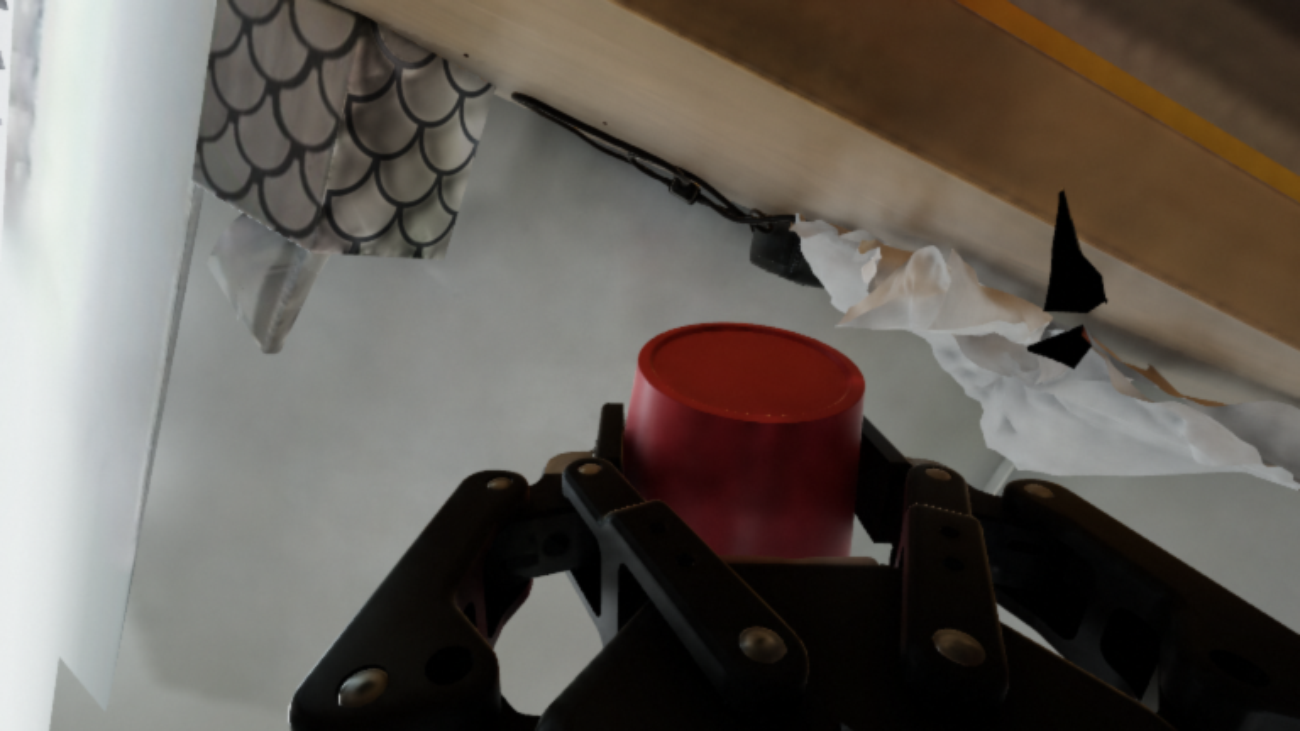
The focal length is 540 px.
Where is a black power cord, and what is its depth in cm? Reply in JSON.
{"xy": [676, 188], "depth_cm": 41.9}
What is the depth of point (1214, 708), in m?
0.07
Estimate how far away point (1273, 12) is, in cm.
18.6
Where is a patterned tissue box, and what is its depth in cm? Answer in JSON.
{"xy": [356, 144], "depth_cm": 30.6}
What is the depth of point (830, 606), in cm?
8.4
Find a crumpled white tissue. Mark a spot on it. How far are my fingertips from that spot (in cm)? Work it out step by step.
Where the fingertips would meet: at (725, 427), depth: about 17.0 cm
Crumpled white tissue: at (911, 298), depth: about 16.6 cm
Ahead = object depth - fingertip depth = 16.6 - 17.0 = -0.4 cm
Right of the fingertips: about 5.7 cm
Down from the fingertips: about -4.0 cm
Distance = sqrt(ahead^2 + right^2 + down^2) = sqrt((-0.4)^2 + 5.7^2 + (-4.0)^2) = 7.0 cm
